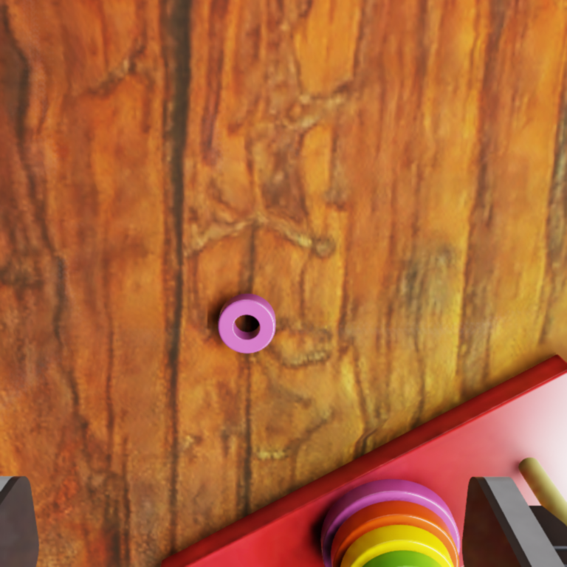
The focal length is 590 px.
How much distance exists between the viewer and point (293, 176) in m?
0.201

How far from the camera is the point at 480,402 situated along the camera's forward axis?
22.3cm

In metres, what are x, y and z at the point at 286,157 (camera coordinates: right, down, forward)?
(0.001, -0.042, 0.200)

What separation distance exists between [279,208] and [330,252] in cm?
2.4

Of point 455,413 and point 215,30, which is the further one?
point 455,413

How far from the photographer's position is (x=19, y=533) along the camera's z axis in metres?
0.111

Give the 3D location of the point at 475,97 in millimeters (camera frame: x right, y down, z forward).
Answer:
(63, -61, 195)

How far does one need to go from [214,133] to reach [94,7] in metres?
0.053

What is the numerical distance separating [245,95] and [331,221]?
5.1 cm

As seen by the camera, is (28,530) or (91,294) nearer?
(28,530)

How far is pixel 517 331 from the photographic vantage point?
220mm

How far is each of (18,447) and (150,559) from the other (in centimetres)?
7.2

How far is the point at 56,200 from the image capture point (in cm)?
20.3

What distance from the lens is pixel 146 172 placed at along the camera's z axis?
0.200 metres

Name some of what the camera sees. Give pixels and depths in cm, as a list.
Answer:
- small purple ring (254, 343): 21.2 cm
- large orange disc (360, 523): 21.0 cm
- largest purple disc (359, 500): 21.7 cm
- yellow disc (427, 545): 20.2 cm

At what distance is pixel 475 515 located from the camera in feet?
0.365

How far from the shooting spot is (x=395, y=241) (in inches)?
8.22

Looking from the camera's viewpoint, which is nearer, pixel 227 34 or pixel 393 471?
pixel 227 34
